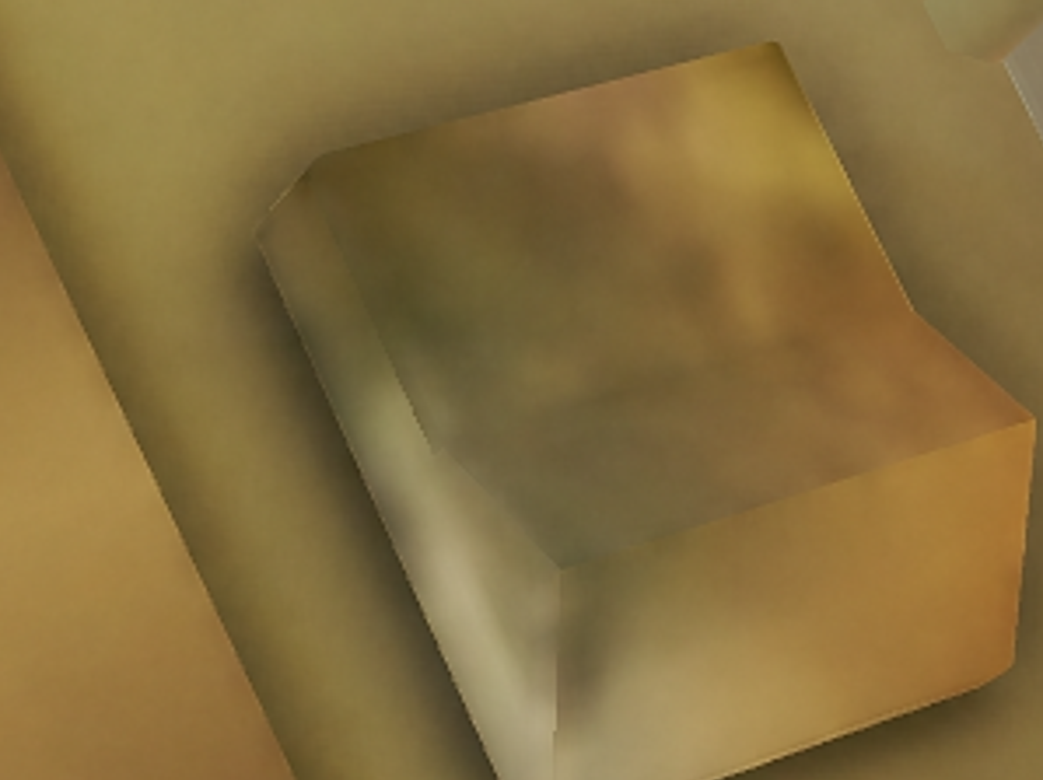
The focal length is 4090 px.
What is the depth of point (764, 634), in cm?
32.4
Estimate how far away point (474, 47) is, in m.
0.355
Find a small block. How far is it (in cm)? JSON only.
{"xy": [708, 379], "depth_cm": 33.1}
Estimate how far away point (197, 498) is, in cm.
32.6
